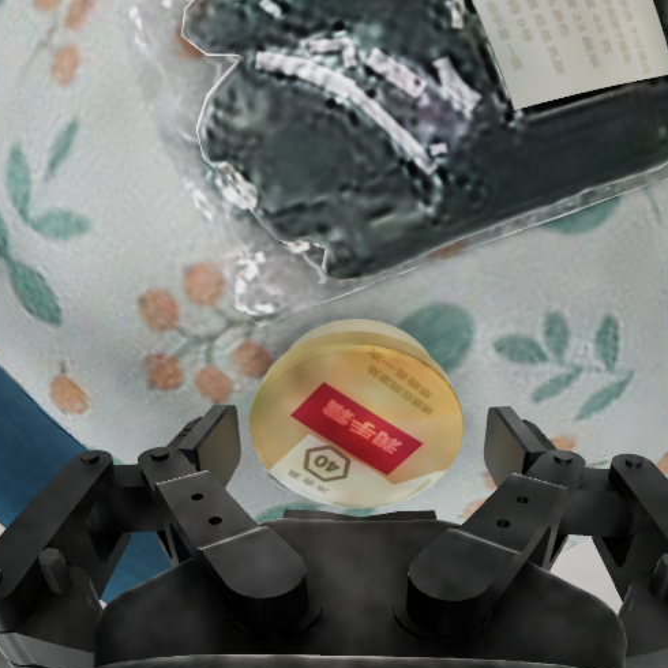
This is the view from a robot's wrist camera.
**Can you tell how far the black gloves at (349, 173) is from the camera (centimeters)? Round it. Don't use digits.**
twelve centimetres

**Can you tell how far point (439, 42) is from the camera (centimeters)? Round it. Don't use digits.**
ten centimetres

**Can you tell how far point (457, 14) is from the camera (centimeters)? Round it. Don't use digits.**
nine centimetres

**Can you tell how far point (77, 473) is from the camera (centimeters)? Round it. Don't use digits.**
nine centimetres

